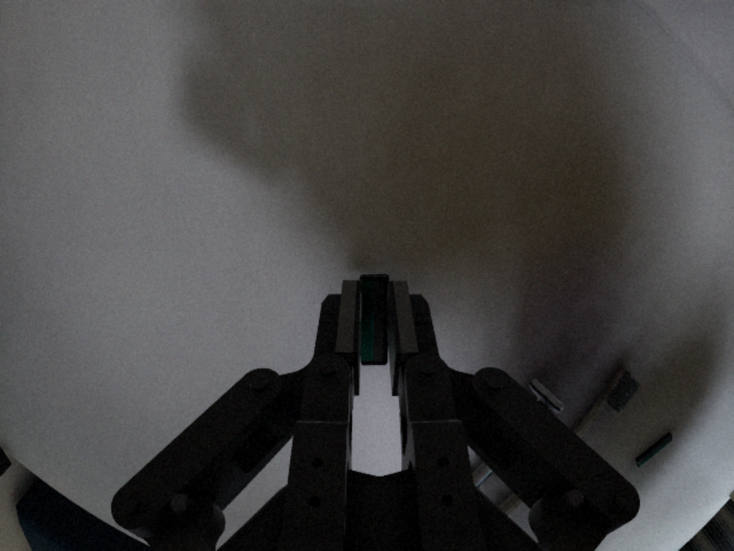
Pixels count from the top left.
- Depth of the razor handle at pixel column 553, row 402 from the viewer?
- 176 millimeters.
- Depth of point column 303, row 305 from the viewer?
- 177 millimeters.
- Depth of the razor cartridge at pixel column 657, row 444 from the viewer?
- 214 millimeters.
